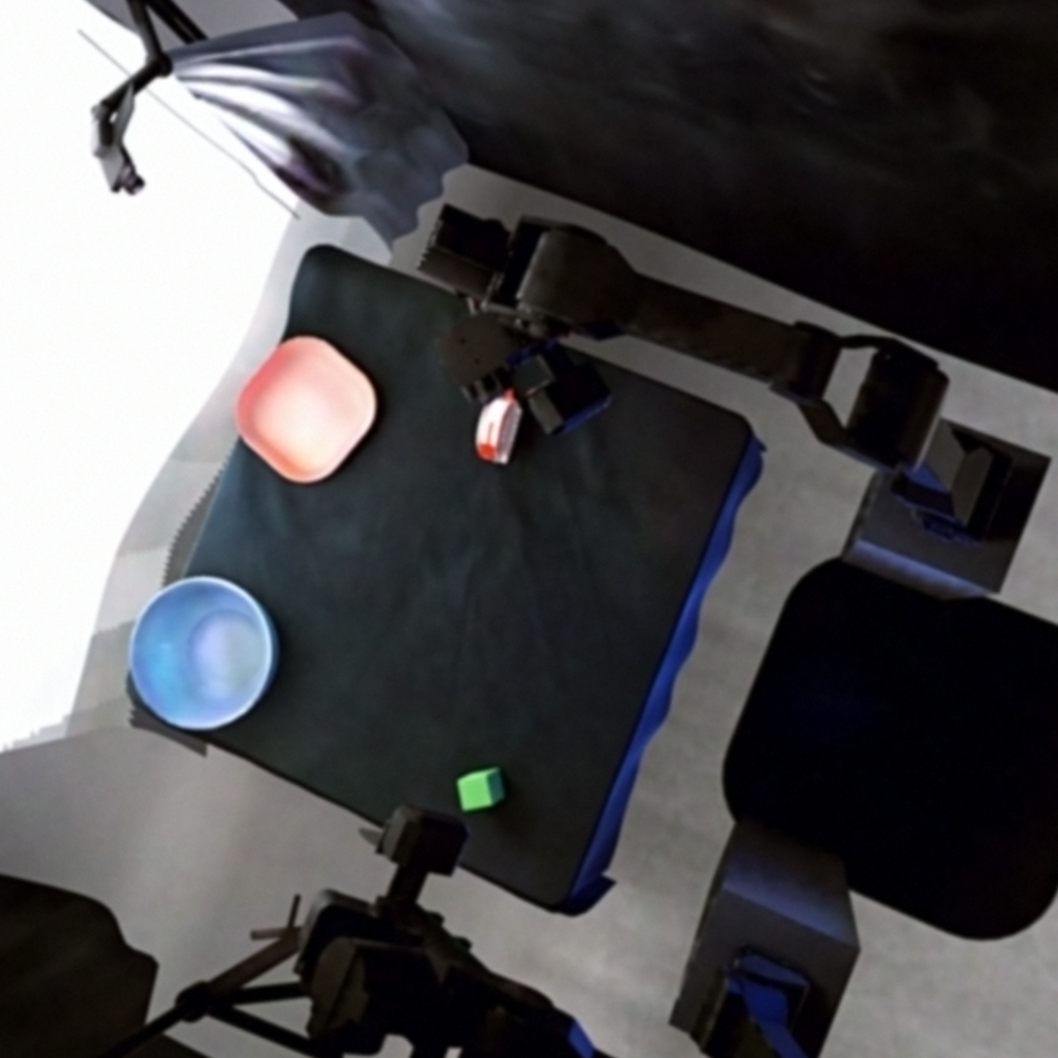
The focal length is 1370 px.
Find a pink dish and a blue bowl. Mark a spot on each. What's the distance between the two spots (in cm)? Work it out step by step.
Pink dish: at (330, 413), depth ≈ 142.9 cm
Blue bowl: at (200, 654), depth ≈ 142.1 cm
Difference in the image plane ≈ 28.4 cm
Depth difference = 142.9 - 142.1 = 0.8 cm
Distance = sqrt(difference in the image plane^2 + depth difference^2) = sqrt(28.4^2 + 0.8^2) = 28.4 cm
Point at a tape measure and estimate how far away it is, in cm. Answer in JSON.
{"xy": [501, 429], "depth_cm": 133.9}
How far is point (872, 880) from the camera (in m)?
1.785
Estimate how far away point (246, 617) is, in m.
1.414
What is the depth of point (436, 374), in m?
1.416
